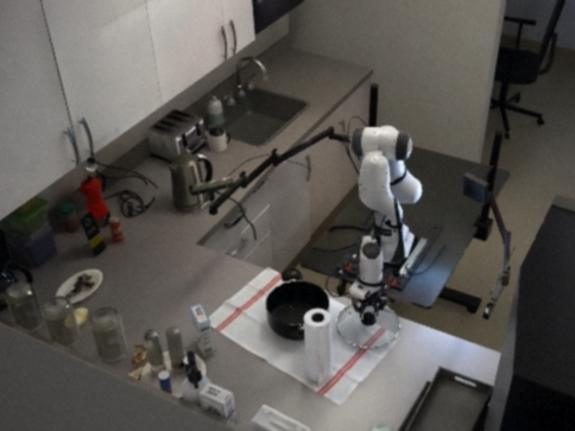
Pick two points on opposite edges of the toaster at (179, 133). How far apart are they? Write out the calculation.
Real size ~ 28.1 cm
Edge pixels: (149, 143), (204, 125)
Size in pixels = sqrt((204 - 149)**2 + (143 - 125)**2) = 58 px
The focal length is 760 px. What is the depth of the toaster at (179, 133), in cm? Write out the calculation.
Distance = focal length * real size / size in pixels = 760 * 28.1 / 58 = 368.2 cm
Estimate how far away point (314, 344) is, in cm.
261.9
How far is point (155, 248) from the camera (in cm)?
328.3
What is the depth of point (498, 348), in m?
4.060
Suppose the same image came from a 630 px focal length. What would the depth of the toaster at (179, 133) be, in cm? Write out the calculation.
Distance = focal length * real size / size in pixels = 630 * 28.1 / 58 = 305.2 cm
